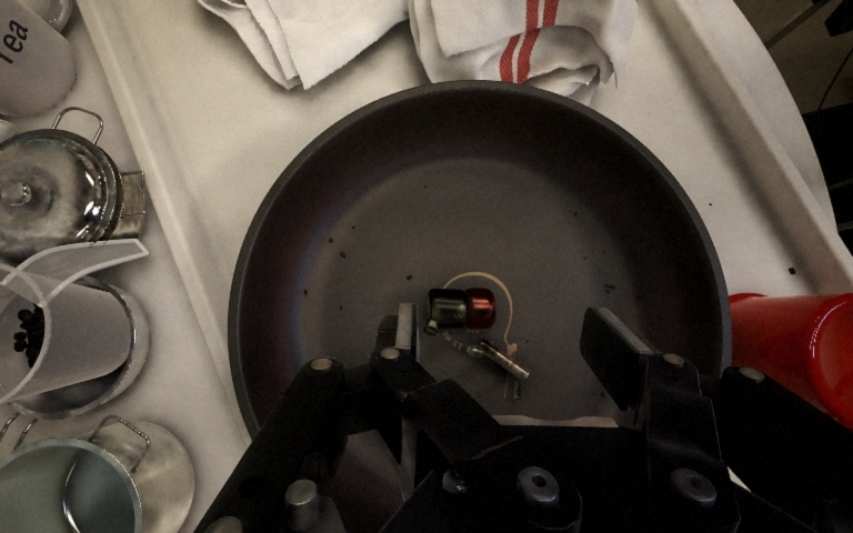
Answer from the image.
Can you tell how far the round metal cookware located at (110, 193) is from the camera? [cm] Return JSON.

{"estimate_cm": 27.3}

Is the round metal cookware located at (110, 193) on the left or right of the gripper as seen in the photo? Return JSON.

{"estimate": "left"}

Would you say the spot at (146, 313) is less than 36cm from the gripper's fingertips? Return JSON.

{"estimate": true}

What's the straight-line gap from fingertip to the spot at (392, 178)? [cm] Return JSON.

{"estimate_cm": 18.0}

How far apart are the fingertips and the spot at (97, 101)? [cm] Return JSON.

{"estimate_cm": 37.4}

